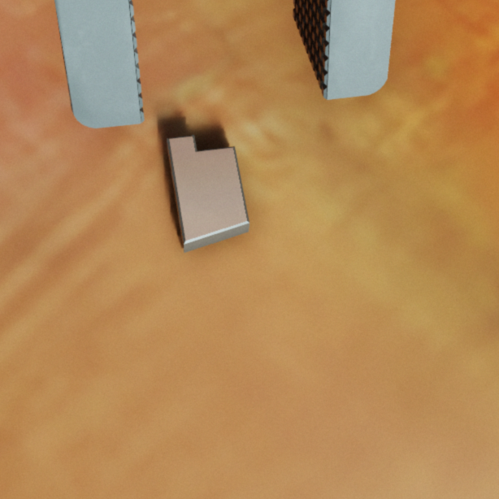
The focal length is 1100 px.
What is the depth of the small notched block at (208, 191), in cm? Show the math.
Actual size ≈ 1.4 cm
Endpoints: (202, 150), (217, 242)
Size in pixels = √((217 − 202)² + (242 − 150)²) = 93 px
Depth = focal length × actual size / size in pixels = 1100 × 1.4 / 93 = 16.6 cm
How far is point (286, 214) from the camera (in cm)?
16.0
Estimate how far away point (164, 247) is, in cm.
15.5
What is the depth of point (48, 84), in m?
0.17
